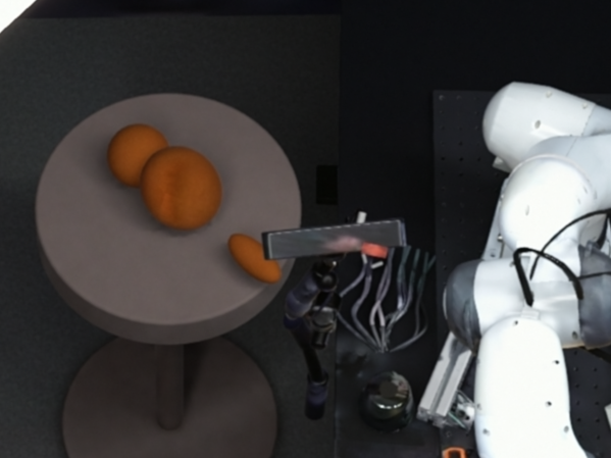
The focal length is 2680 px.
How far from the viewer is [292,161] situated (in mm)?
4709

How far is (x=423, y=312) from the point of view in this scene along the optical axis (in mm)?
3718

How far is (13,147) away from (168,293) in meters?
1.041

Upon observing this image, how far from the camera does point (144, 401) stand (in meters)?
4.447

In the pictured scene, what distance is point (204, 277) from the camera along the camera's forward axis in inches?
147.71

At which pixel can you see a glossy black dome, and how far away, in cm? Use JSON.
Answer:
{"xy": [383, 402], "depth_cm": 360.9}

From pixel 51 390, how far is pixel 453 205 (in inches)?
38.08

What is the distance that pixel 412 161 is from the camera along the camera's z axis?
12.648 feet

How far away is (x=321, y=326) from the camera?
3.439 meters

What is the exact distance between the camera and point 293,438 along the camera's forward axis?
14.594ft

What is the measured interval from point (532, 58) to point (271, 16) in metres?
1.001

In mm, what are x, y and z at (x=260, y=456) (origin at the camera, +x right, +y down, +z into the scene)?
(-74, 375, 4407)

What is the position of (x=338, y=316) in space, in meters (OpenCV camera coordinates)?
(0.045, 0.122, 3.724)

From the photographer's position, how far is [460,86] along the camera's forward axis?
3.919 meters

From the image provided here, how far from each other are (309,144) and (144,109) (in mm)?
879

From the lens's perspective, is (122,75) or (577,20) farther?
(122,75)

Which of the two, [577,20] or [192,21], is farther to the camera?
[192,21]
